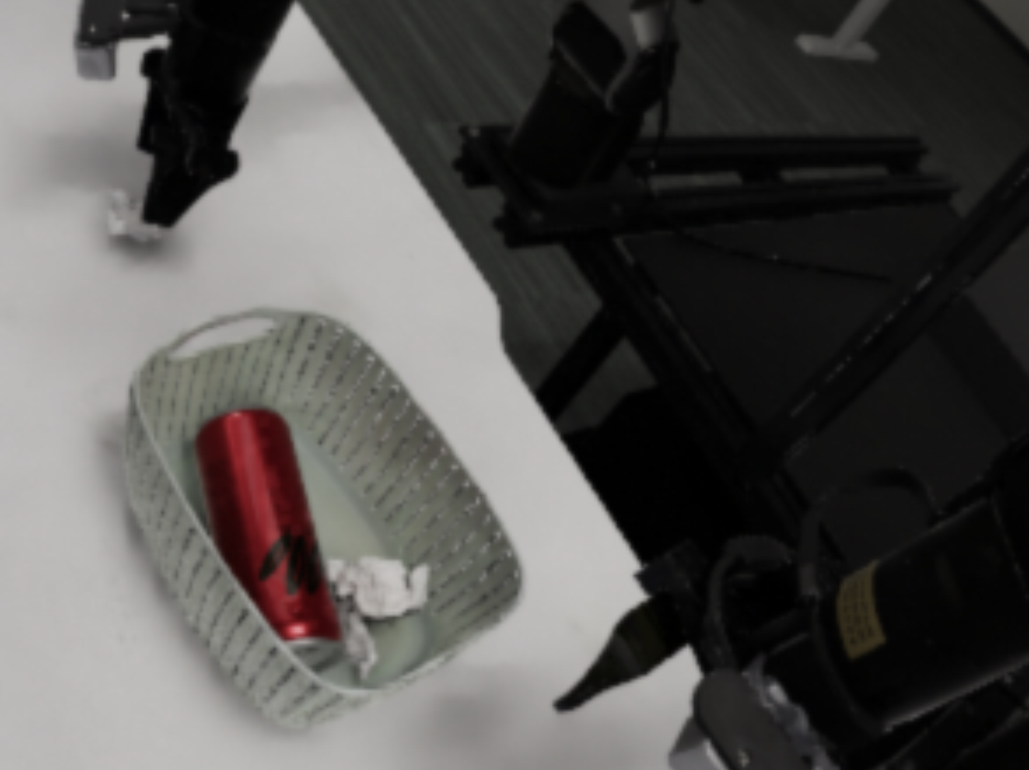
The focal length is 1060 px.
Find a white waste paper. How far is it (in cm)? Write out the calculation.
Location: (397, 593)
Edges: (336, 588), (426, 588)
Size in pixels = 426 - 336 = 90 px
Actual size ≈ 4.8 cm
Distance from the camera = focal length · actual size / size in pixels = 1060 · 4.8 / 90 = 56.5 cm
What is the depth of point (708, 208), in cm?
100.6
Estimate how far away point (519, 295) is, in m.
2.024
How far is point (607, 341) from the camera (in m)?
1.124
